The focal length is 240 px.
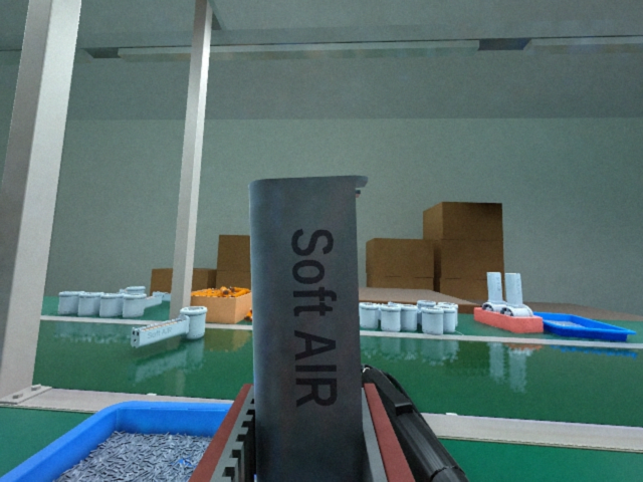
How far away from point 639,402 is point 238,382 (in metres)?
0.57

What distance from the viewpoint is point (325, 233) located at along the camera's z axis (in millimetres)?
62

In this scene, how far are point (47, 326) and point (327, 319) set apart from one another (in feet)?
2.92

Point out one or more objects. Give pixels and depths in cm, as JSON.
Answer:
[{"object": "fan", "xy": [162, 331], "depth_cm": 47.5}, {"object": "cylindrical appliance", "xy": [388, 324], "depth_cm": 63.2}, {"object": "blue screw tray", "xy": [151, 423], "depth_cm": 23.8}, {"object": "housing", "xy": [291, 258], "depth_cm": 6.3}]

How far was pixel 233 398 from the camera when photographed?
31.5cm

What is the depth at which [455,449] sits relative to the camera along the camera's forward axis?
237mm

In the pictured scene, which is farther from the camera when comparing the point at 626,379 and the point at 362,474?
the point at 626,379

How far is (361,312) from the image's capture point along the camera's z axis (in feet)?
2.22

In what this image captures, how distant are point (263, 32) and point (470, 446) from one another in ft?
3.69

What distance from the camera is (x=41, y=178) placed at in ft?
1.07

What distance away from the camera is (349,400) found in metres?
0.06

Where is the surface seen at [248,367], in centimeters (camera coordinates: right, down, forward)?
(-12.5, 21.6, 40.8)

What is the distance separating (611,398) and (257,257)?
56.4 cm

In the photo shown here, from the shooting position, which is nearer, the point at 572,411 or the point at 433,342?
the point at 572,411

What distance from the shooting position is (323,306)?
6.2cm

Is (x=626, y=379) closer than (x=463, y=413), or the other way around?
(x=463, y=413)

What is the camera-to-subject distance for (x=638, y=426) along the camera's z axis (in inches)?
11.14

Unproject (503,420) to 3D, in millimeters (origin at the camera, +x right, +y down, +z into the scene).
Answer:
(217, 214, 283)
